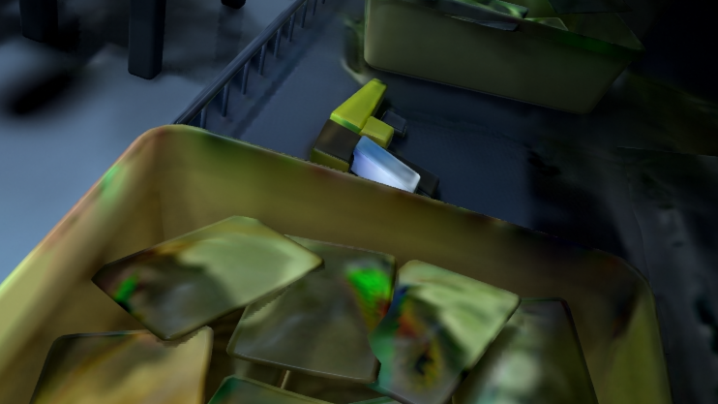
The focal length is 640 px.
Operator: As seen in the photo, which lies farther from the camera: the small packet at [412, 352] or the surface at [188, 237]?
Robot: The surface at [188, 237]
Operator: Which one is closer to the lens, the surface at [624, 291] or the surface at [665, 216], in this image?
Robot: The surface at [624, 291]
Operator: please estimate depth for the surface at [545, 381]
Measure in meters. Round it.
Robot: 0.21 metres
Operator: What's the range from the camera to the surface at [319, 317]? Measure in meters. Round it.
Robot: 0.21 metres
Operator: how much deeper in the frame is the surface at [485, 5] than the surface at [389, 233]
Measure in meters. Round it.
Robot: 0.21 metres
